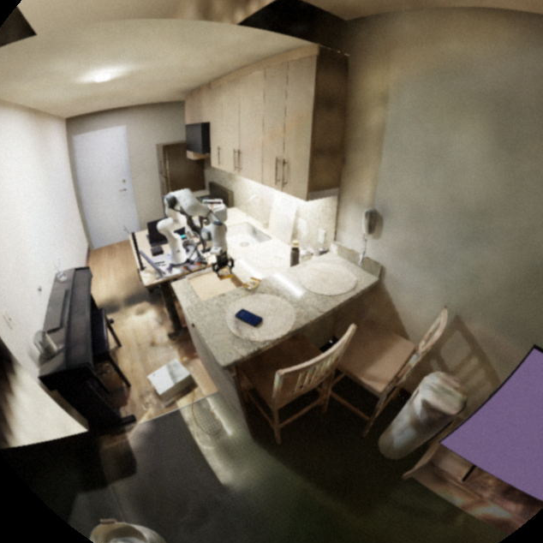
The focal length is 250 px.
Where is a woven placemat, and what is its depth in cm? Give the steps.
Position in the image: (282, 316)
Endpoints: (225, 317), (295, 317)
Size in the image = 295 - 225 = 70 px
Physical size ≈ 38.0 cm
Distance = focal length × physical size / size in the image = 250 × 38.0 / 70 = 135.7 cm
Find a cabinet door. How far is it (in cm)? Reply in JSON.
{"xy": [274, 150], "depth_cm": 173.5}
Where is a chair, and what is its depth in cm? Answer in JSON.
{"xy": [373, 363], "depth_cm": 136.5}
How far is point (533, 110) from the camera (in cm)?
66.3
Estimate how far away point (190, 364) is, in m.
1.968
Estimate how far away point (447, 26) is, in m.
0.808
